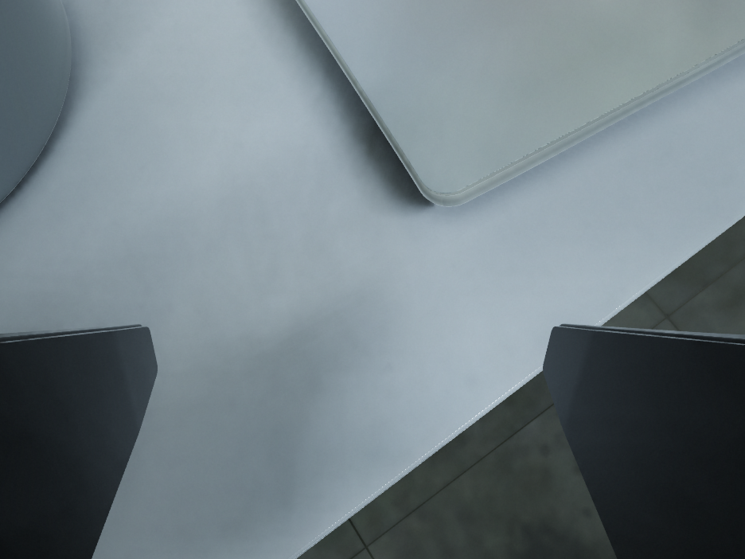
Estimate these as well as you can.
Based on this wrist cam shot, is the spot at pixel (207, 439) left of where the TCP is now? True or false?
true

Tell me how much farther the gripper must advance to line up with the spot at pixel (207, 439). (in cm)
2.7

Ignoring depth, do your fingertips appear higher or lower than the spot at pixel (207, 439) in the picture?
higher

